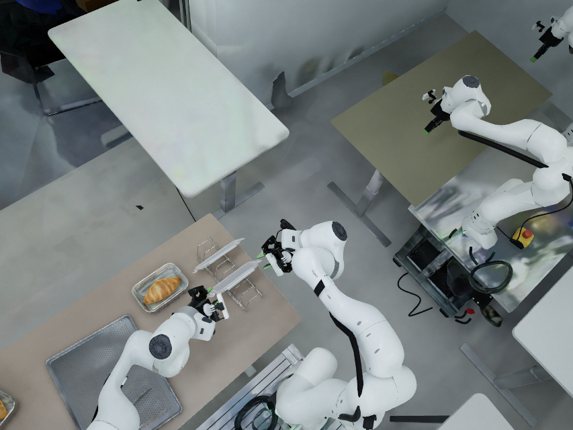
The distance from the camera to the spot at pixel <389, 206> comes out to 3.1 meters.
Given the metal baking tray at <52, 363> and the spot at pixel <486, 322>, the farther one from the lens is the spot at pixel <486, 322>.
The direct distance between the spot at pixel <46, 192> and the clear plastic lid at <252, 265> works out to 1.7 meters.
